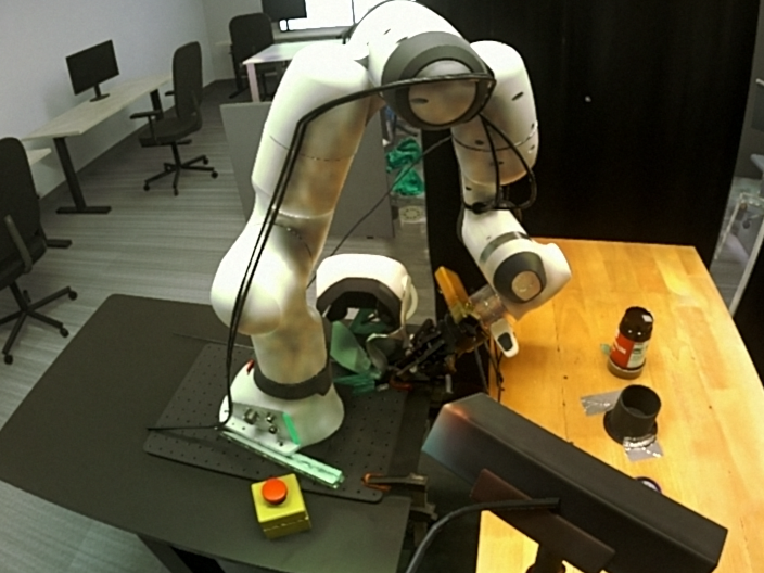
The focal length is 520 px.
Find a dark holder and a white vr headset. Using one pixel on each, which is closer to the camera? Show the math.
Dark holder: pixel (620, 424), depth ≈ 80.2 cm
White vr headset: pixel (336, 276), depth ≈ 93.6 cm
Compare the depths: 80.2 < 93.6
Closer to the camera: dark holder
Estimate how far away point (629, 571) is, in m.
0.208
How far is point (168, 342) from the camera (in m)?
1.136
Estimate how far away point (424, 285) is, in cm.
265.7
